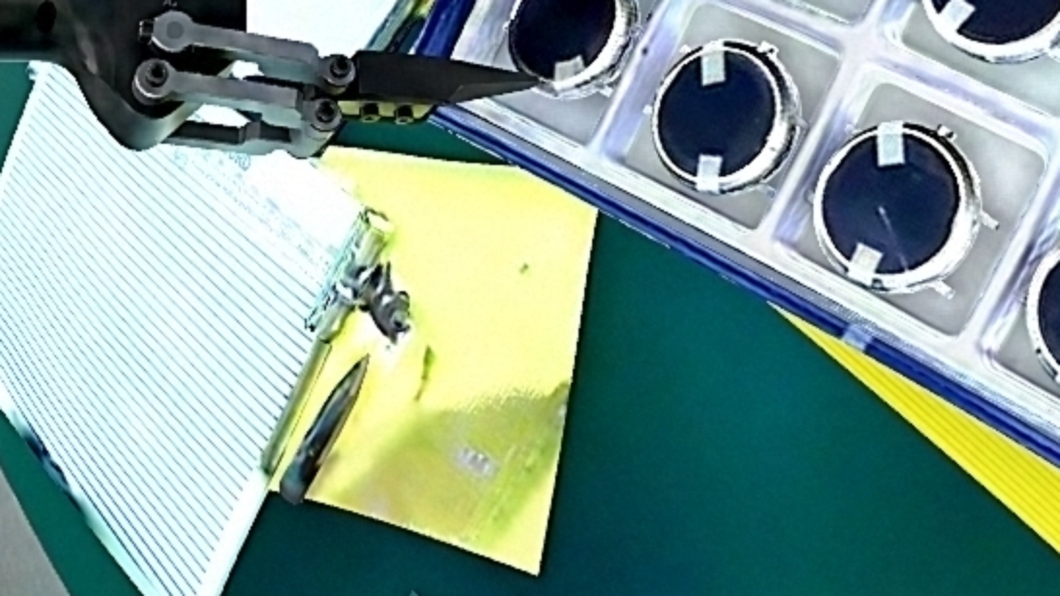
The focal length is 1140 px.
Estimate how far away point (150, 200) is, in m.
0.504
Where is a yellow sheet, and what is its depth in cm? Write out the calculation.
Pixel: (424, 439)
Opposite edges: (403, 527), (459, 163)
Apparent size = √((459 - 403)² + (527 - 163)²) = 368 px
True size ≈ 14.1 cm
Depth = focal length × true size / apparent size = 1140 × 14.1 / 368 = 43.7 cm
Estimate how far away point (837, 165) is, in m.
0.295
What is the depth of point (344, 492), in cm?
44.5
